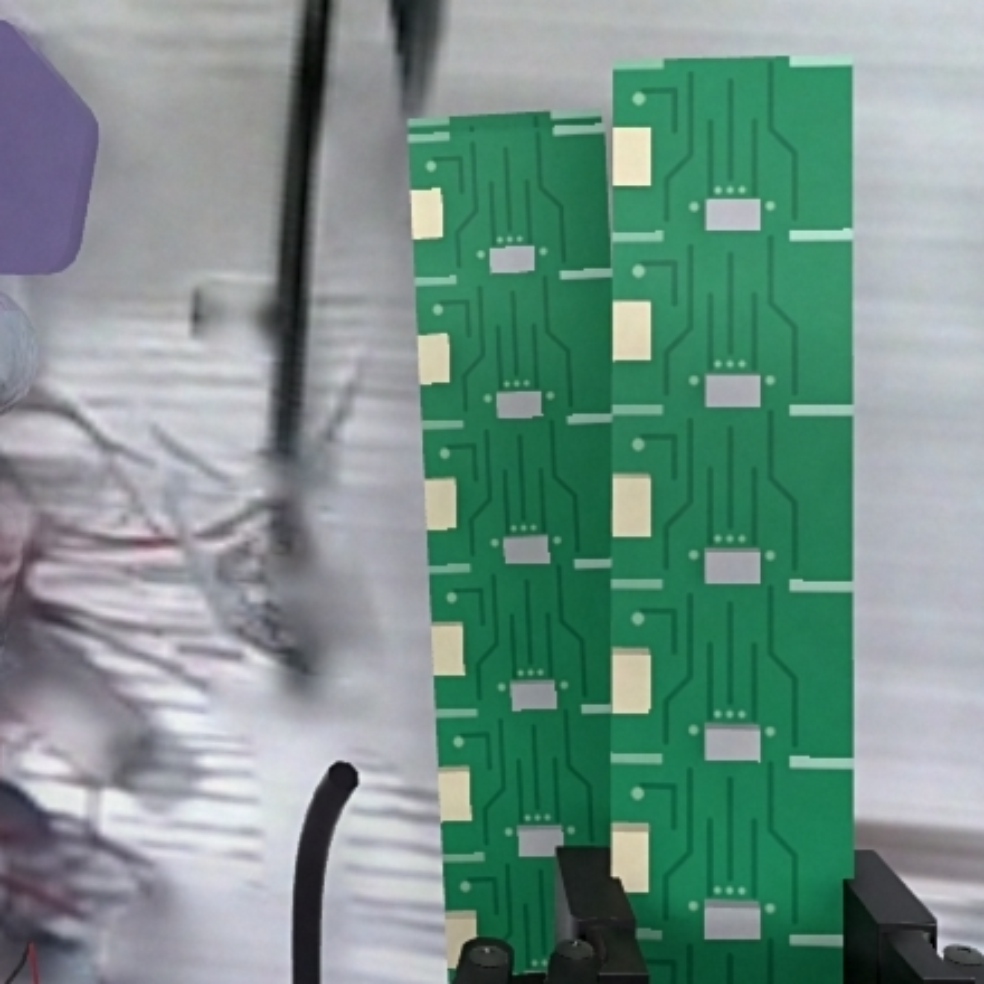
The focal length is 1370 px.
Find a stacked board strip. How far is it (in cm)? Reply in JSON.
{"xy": [685, 604], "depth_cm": 17.8}
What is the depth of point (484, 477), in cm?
21.3
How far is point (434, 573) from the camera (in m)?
0.21
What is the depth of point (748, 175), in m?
0.18
